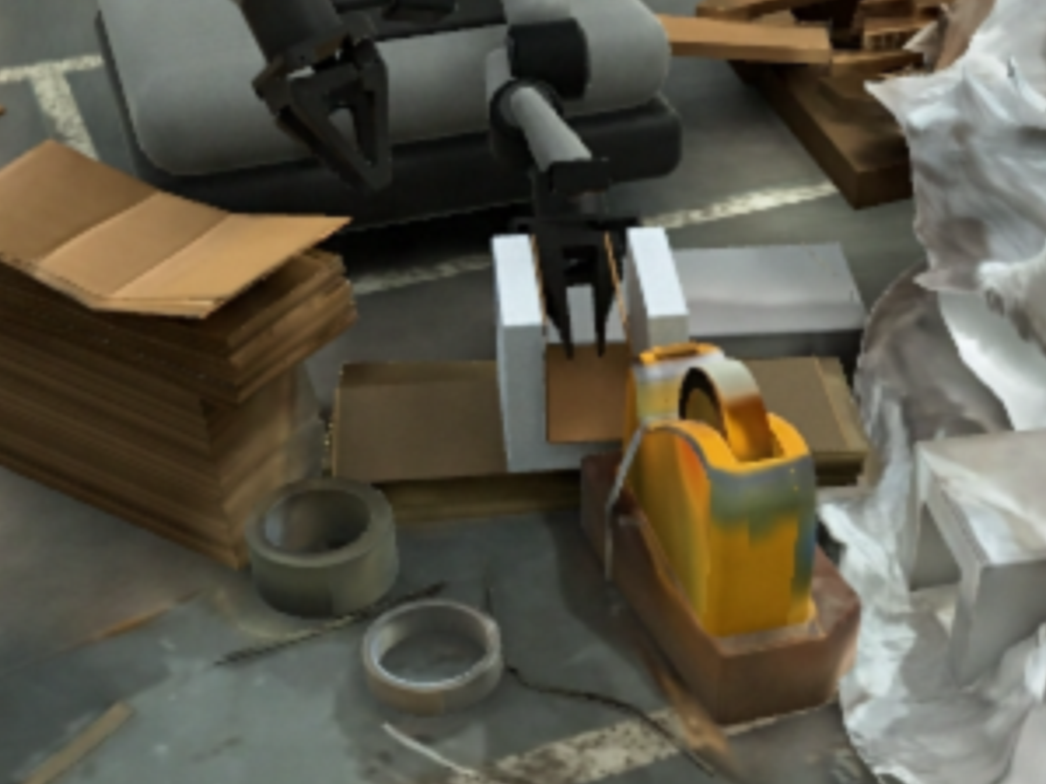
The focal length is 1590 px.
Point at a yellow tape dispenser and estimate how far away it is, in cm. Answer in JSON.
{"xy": [732, 512], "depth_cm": 92.3}
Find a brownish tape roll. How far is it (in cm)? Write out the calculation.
Position in the image: (288, 572)
Endpoints: (248, 559), (394, 535)
Apparent size = sqrt((394 - 248)^2 + (559 - 535)^2) = 148 px
True size: about 10.0 cm
Depth = focal length * true size / apparent size = 1590 * 10.0 / 148 = 107.4 cm
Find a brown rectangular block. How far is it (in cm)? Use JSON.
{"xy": [715, 670], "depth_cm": 98.9}
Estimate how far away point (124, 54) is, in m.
1.385
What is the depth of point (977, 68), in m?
1.351
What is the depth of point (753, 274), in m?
1.396
